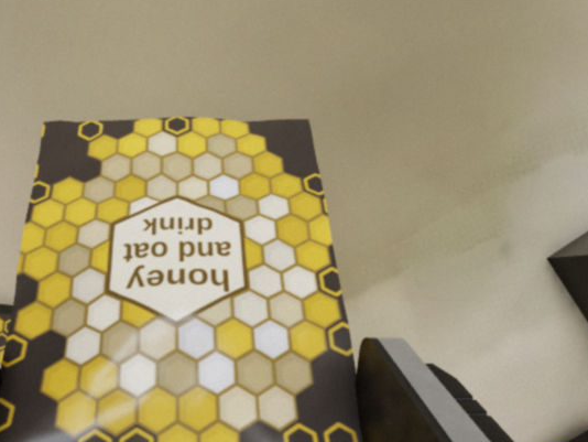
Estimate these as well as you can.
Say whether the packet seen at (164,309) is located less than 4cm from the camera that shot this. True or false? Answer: false
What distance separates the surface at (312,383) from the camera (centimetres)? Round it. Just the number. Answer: 9
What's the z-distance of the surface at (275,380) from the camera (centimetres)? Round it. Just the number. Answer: 9
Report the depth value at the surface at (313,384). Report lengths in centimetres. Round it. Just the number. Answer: 9
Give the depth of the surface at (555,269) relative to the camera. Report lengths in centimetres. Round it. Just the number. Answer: 24
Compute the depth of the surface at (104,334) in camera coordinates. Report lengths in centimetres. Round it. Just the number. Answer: 9
